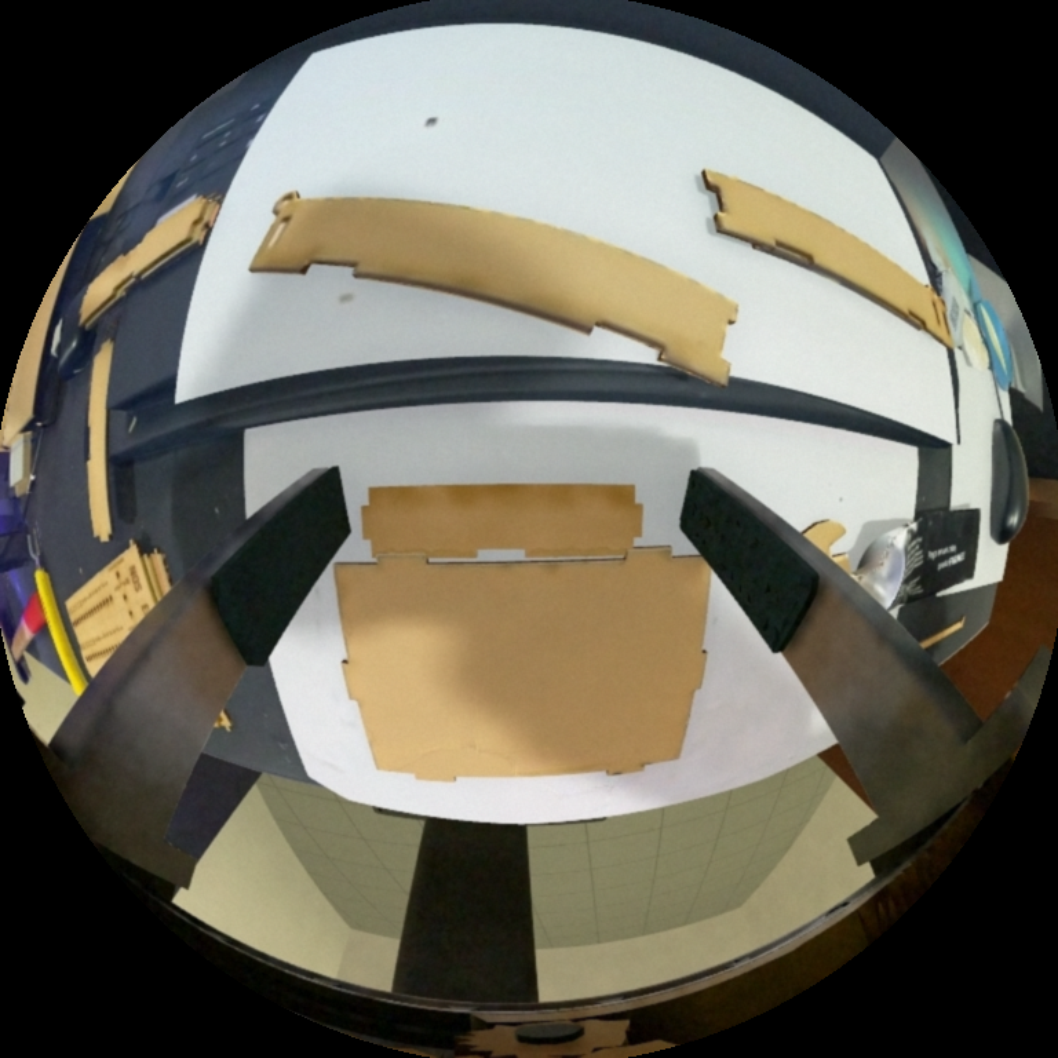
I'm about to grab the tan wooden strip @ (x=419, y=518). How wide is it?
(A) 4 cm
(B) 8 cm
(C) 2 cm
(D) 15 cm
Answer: C
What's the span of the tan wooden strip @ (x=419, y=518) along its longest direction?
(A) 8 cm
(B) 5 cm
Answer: A
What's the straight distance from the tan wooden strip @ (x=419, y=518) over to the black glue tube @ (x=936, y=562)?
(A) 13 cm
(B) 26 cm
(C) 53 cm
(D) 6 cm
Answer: B
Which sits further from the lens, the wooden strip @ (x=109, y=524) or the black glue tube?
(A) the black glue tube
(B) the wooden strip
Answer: A
